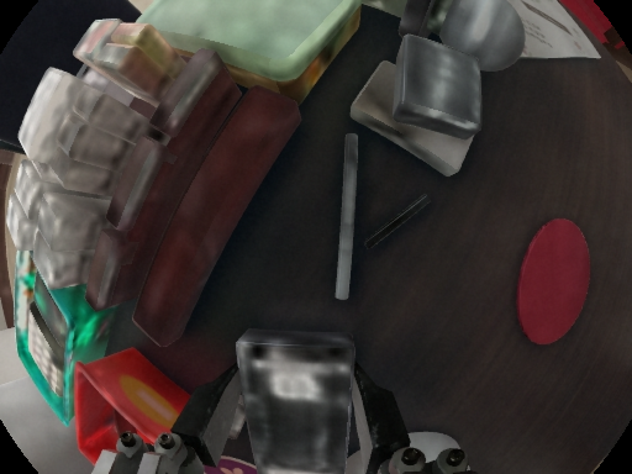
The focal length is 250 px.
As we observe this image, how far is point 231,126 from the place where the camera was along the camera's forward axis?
0.347 feet

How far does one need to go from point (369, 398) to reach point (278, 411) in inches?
2.00

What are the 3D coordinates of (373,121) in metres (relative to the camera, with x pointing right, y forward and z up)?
(0.029, 0.114, 0.057)

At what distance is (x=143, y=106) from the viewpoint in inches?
5.16

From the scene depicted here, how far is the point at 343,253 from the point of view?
0.396 feet

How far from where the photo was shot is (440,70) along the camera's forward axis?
0.293 ft

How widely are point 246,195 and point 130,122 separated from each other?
68 millimetres

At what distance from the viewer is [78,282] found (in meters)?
0.092

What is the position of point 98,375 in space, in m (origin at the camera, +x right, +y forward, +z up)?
(-0.126, 0.090, -0.080)

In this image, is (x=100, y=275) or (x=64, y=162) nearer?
(x=64, y=162)

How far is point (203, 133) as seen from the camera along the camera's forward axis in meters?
0.118

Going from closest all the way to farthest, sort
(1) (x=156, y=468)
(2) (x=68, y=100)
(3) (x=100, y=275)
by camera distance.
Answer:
1. (1) (x=156, y=468)
2. (2) (x=68, y=100)
3. (3) (x=100, y=275)

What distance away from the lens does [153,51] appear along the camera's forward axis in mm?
71

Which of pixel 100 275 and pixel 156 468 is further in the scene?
pixel 100 275

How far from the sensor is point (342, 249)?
0.121m

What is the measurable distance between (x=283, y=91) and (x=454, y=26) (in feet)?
0.329

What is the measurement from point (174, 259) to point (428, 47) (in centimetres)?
16.1
